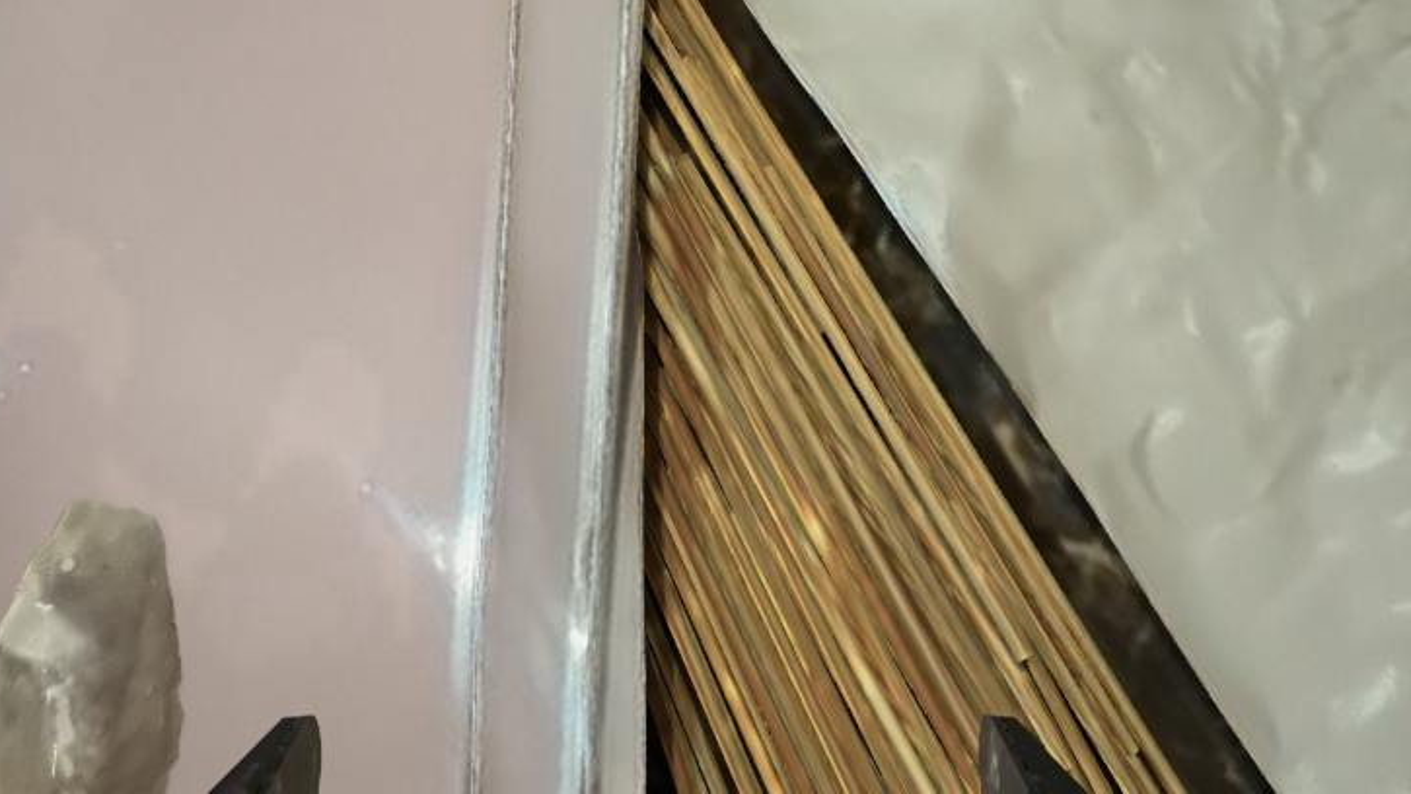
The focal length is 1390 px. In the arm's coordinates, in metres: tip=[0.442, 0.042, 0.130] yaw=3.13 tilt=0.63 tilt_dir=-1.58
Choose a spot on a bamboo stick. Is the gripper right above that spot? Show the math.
Bamboo stick: pixel (732, 629)
Going straight down, the gripper lands at: (660, 699)
Error right in the image ≈ 0.015 m
Error up in the image ≈ 0.014 m
Image right, in the arm's axes = (cos(yaw), sin(yaw)) = (cos(3.13), sin(3.13)) = (-1.000, 0.012)
Image up, in the arm's axes = (-sin(yaw), cos(yaw)) = (-0.012, -1.000)
Move = error right × image right + error up × image up = 0.015 × (-1.000, 0.012) + 0.014 × (-0.012, -1.000) = (-0.015, -0.014) m
New position = tip + move = (0.442, 0.042) + (-0.015, -0.014) = (0.427, 0.028) m
Distance to move = √((-0.015)² + (-0.014)²) = 0.021 m
Lined up (within 0.02 m)? 0.021 ≥ 0.02, so no
